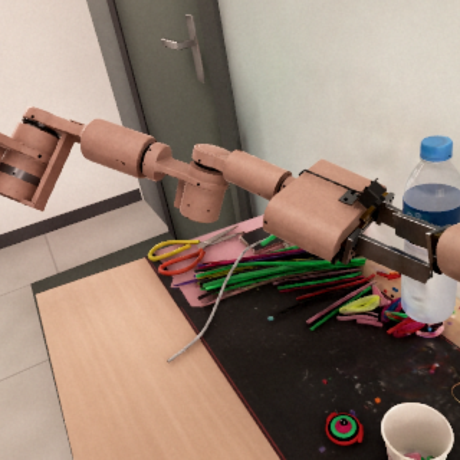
How far is the white paper cup located at (426, 429) from where the picture was taken? Answer in m.

0.518

Is the coiled pipe cleaner disc located at (345, 430)'s width bigger than 0.1 m?

Nope.

